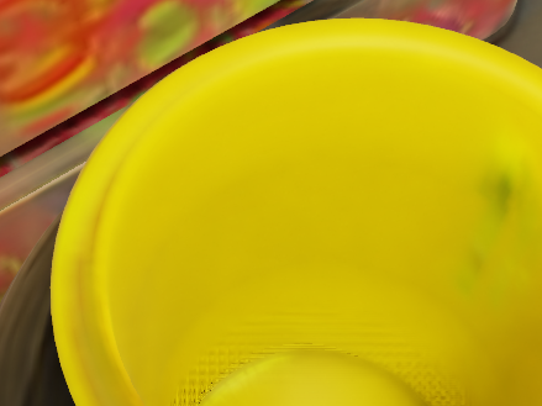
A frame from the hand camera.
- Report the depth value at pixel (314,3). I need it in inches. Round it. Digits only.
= 5
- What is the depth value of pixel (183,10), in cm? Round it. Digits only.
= 12
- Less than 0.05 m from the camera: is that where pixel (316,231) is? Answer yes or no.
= no
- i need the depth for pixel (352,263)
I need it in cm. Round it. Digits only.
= 7
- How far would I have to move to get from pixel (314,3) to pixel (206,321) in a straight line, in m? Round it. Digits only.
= 0.07
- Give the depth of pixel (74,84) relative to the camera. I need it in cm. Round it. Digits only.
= 11
